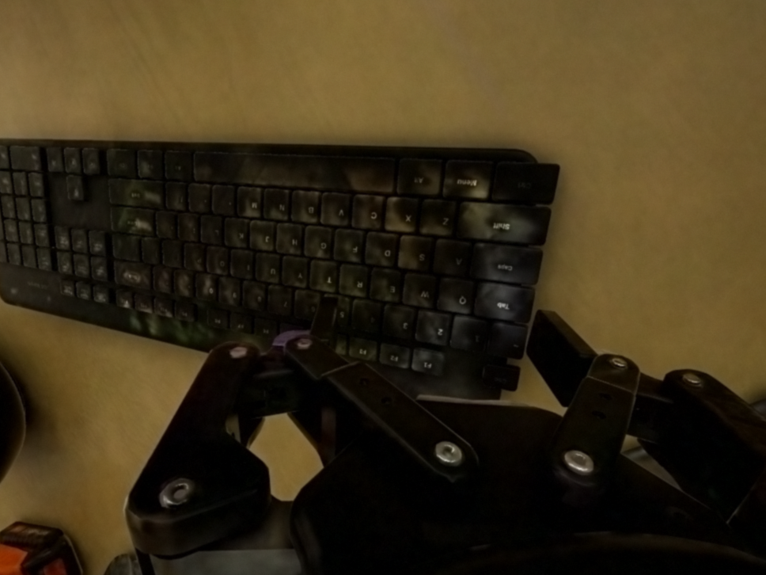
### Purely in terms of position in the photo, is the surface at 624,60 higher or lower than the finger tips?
Higher

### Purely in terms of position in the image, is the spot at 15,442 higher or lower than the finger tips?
Lower

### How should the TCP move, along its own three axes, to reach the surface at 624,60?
Right 0.085 metres, up 0.102 metres and forward 0.048 metres

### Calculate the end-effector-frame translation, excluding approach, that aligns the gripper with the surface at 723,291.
Right 0.138 metres and up 0.006 metres

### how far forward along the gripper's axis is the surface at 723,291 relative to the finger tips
0.012 metres

